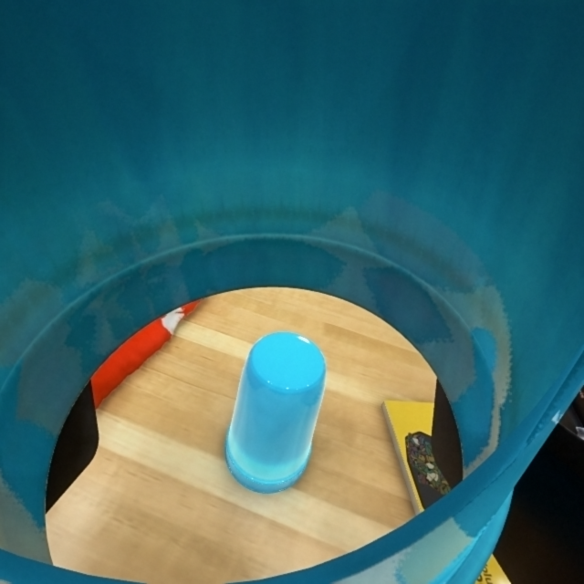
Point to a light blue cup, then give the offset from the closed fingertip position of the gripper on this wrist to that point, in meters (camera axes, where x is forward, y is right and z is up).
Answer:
[266,456], offset (0.151, -0.012, -0.095)

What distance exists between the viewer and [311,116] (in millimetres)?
58

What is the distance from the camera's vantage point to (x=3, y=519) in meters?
0.04

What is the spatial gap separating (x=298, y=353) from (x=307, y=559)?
0.479 feet

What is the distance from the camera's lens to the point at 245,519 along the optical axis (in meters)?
0.23

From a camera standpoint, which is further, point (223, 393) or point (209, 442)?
point (223, 393)

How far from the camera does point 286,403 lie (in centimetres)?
19.4

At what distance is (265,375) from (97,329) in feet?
0.46

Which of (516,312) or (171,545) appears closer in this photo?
(516,312)

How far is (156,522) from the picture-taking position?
0.23 metres

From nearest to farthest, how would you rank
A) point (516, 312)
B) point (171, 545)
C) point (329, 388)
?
1. point (516, 312)
2. point (171, 545)
3. point (329, 388)

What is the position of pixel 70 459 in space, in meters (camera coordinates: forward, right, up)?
(0.059, -0.041, -0.031)

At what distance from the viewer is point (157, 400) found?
11.73 inches

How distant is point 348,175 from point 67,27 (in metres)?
0.05

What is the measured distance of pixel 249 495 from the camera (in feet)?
0.81

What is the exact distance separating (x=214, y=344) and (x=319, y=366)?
0.19 meters

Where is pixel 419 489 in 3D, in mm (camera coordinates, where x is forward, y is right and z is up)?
(262, 105, -163)

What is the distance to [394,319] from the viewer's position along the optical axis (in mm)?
73
